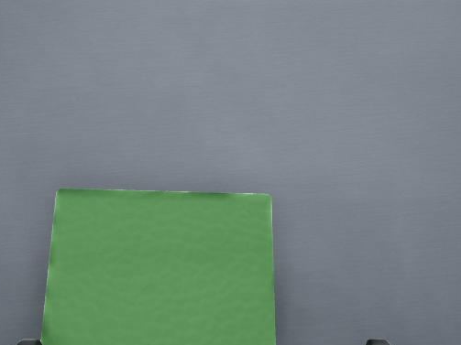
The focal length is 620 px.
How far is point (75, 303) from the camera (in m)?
0.162
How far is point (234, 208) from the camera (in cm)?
17.4
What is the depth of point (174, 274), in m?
0.167
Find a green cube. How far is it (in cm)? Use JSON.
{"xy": [141, 280], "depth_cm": 16.5}
